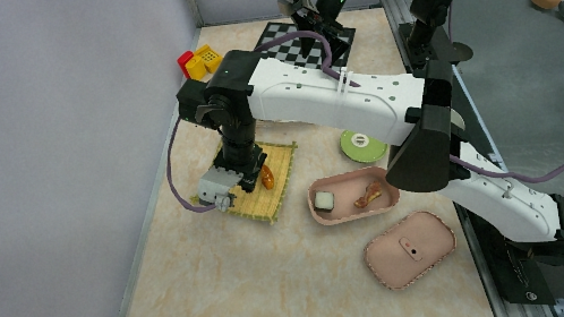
Operator: I'd like the distance from the camera to the pink lunch box lid at (421,243). (in centimetres) No need to be exact.
Robot: Around 47cm
Operator: How far does the meat at (365,200) lie from the point of view of this shot in centimetres? No need to be exact.
Robot: Around 51cm
Operator: Give the 3D distance separating the pink lunch box lid at (421,243) and the spot at pixel (555,37). (in centimetres) No need to be exact.
Robot: Around 81cm
